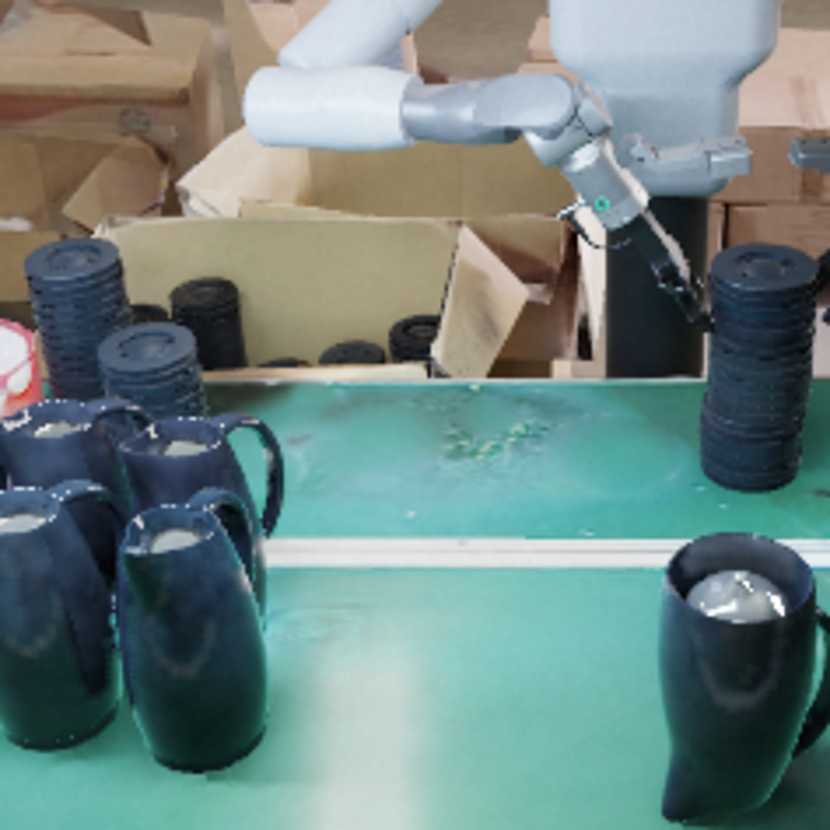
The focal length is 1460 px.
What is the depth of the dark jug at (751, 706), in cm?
118.8
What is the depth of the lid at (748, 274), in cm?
151.6
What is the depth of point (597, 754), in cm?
128.0
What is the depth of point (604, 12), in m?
1.61
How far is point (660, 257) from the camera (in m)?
1.51
